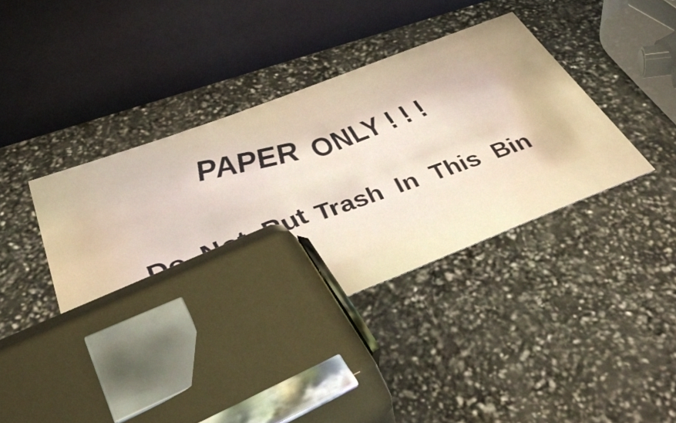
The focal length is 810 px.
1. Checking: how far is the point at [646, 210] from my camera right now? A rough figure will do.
Roughly 36 cm
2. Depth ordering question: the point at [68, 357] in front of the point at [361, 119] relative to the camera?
Yes
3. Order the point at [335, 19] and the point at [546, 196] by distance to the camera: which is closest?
The point at [546, 196]
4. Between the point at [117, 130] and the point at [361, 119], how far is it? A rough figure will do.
Roughly 13 cm
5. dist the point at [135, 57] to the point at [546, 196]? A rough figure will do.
Roughly 21 cm
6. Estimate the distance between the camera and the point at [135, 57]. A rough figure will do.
Roughly 40 cm
